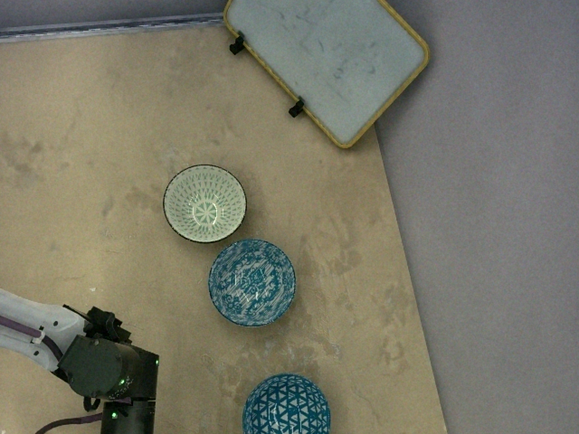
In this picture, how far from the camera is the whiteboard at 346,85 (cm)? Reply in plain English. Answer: It's 76.4 cm away.
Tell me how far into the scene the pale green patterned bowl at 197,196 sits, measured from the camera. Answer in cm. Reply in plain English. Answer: The pale green patterned bowl at 197,196 sits about 76.8 cm away.
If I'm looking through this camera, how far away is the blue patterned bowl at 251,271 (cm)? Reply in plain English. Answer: Depth: 73.9 cm.
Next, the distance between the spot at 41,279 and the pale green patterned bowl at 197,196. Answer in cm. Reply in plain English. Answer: ~25.0 cm
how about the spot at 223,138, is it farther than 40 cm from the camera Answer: Yes.
